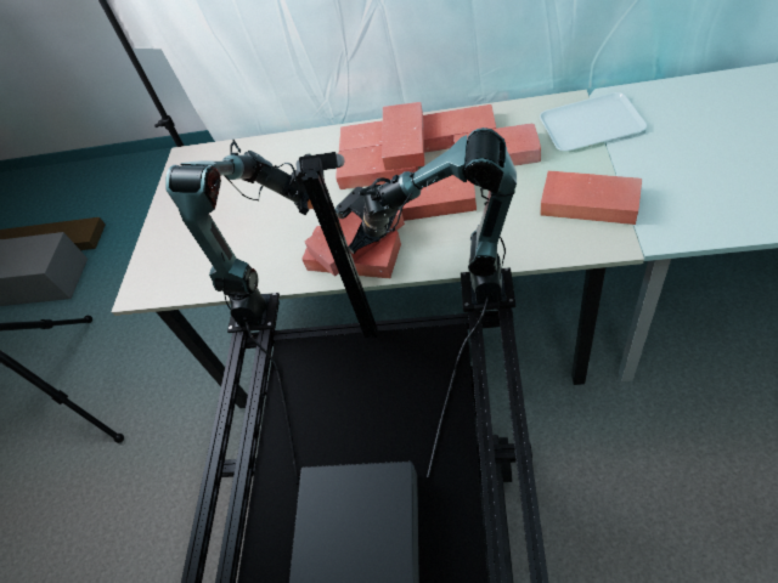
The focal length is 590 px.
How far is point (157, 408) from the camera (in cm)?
231.1
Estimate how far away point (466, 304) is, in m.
1.396
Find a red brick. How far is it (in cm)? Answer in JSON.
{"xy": [400, 118], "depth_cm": 175.4}
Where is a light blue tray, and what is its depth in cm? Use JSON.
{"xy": [592, 120], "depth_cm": 173.7}
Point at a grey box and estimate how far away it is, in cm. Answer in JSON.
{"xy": [32, 276], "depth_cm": 262.7}
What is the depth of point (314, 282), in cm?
156.1
